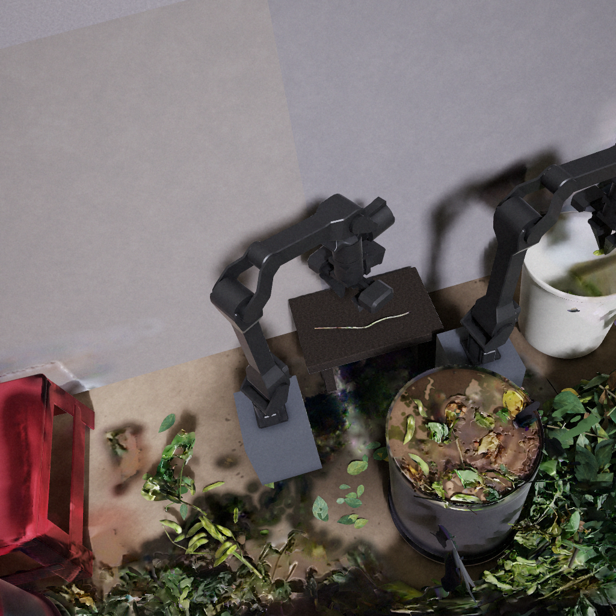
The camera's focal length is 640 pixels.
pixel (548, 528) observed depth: 1.08 meters
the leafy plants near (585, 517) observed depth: 1.11 meters
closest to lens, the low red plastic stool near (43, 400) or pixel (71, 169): pixel (71, 169)
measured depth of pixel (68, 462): 1.54 meters
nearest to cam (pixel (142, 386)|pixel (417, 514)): pixel (417, 514)
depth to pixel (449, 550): 1.23 meters
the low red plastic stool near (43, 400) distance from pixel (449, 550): 0.90 meters
